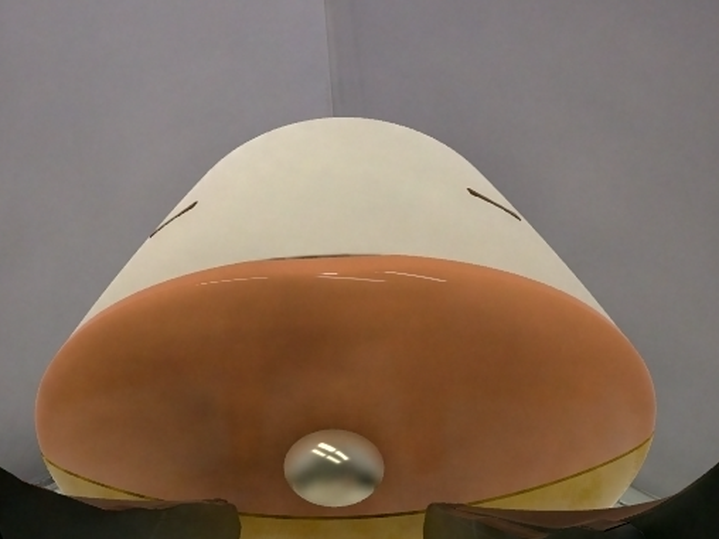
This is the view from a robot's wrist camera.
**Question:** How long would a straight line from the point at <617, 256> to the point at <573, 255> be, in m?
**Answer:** 0.034 m.

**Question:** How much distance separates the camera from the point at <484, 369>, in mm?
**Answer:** 84 mm.

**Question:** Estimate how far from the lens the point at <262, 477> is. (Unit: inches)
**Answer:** 3.8 in.

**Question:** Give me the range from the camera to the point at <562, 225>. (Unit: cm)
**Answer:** 26.9 cm.

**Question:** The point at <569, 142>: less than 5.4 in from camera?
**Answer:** No.

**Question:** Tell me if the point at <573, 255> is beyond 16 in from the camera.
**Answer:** No.

